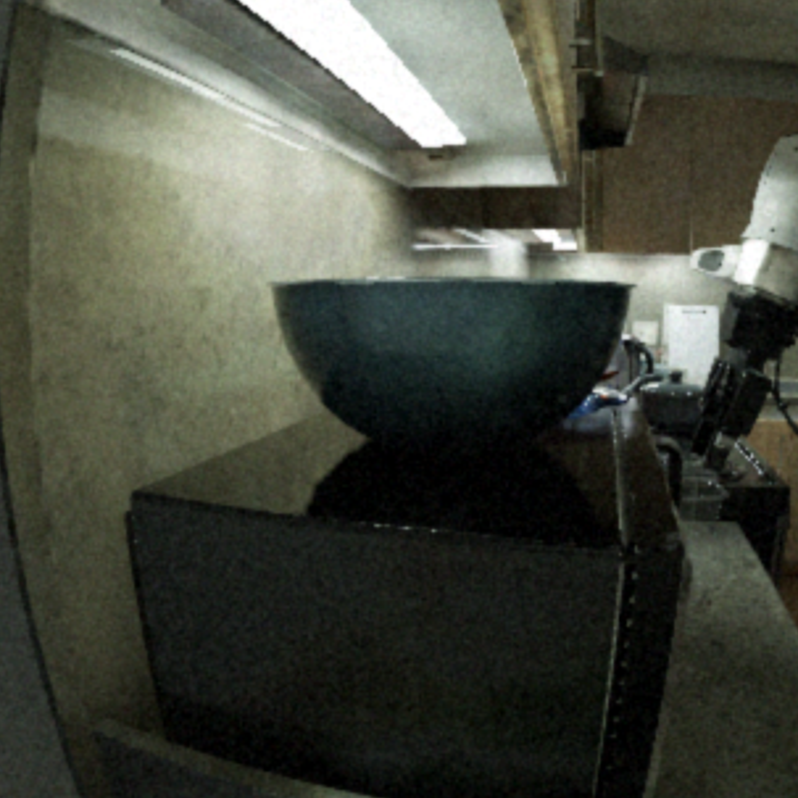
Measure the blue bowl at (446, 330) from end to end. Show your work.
Physical size ~ 22.3 cm
Edges: (294, 364), (608, 364)
Size in pixels = 608 - 294 = 314 px
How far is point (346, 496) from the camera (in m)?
0.38
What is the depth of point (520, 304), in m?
0.39
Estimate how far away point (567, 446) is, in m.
0.52
